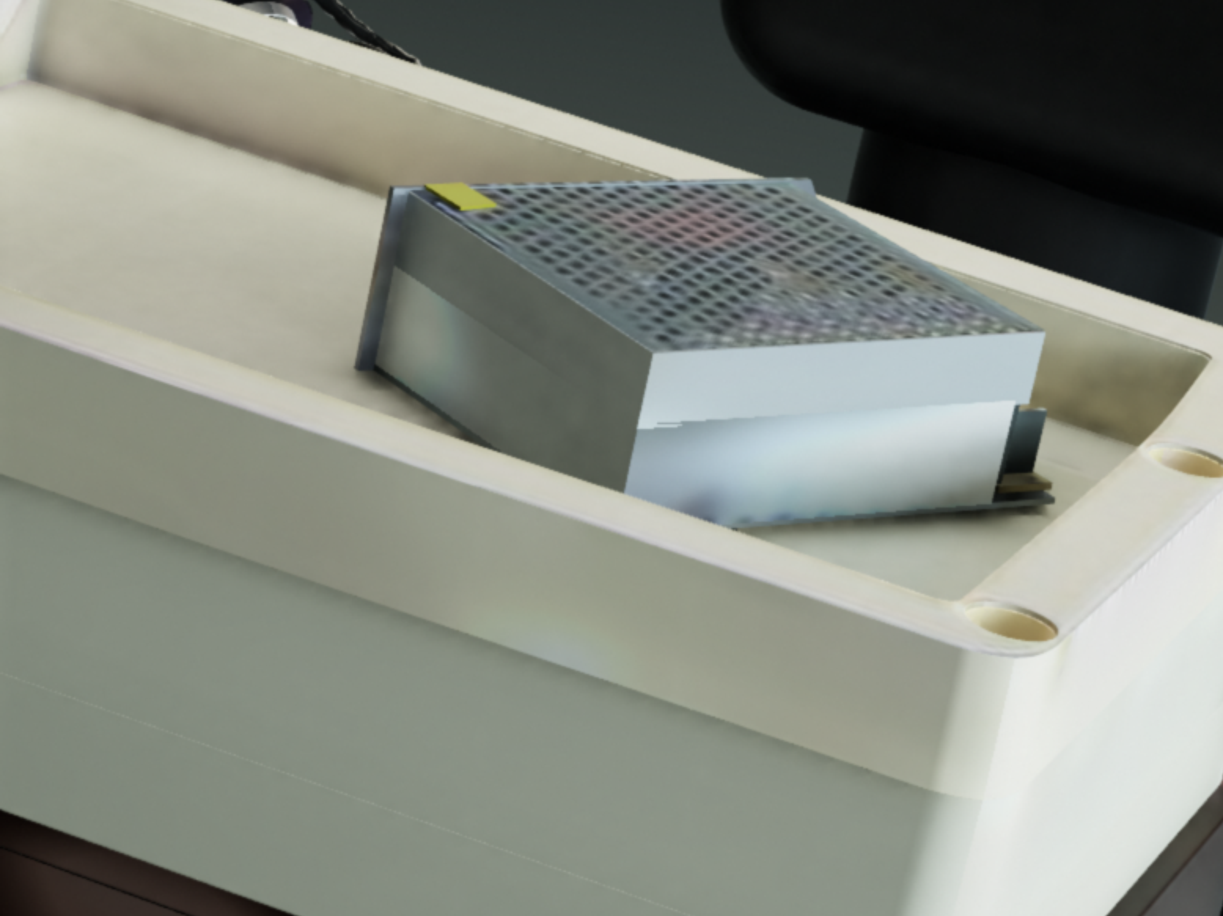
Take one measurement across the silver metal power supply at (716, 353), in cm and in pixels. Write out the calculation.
Physical span ≈ 14.7 cm
Endpoints: (355, 359), (1042, 348)
Apparent span = √((1042 - 355)² + (359 - 348)²) = 687 px
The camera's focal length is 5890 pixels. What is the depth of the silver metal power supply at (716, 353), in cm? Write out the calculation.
Distance = focal length · physical span / apparent span = 5890 · 14.7 / 687 = 126.0 cm
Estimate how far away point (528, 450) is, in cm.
122.3
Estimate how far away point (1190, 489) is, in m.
1.233
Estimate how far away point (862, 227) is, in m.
1.299
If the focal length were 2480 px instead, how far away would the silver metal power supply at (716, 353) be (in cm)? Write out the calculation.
Distance = focal length · physical span / apparent span = 2480 · 14.7 / 687 = 53.1 cm
